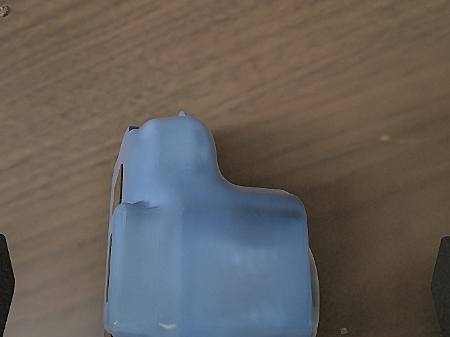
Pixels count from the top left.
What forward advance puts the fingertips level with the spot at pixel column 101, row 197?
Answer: 1.8 inches
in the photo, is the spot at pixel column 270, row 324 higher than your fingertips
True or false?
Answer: False
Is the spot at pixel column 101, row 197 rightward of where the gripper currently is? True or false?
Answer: False
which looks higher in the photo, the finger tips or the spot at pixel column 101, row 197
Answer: The spot at pixel column 101, row 197
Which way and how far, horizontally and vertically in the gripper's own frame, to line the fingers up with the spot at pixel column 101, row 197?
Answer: Left by 1.4 inches; down by 0.8 inches
